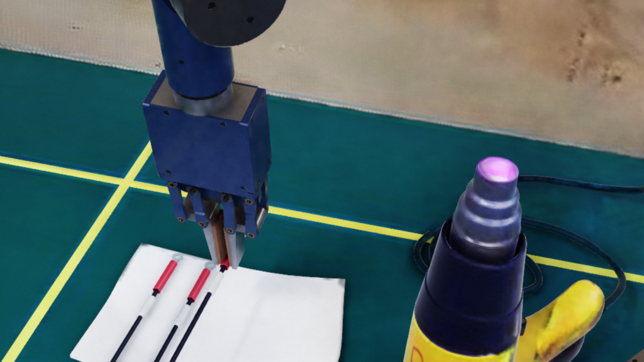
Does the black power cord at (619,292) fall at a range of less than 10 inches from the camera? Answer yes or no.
No
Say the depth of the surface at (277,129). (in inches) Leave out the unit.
41.3
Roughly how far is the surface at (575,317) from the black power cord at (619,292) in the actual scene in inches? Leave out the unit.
4.4
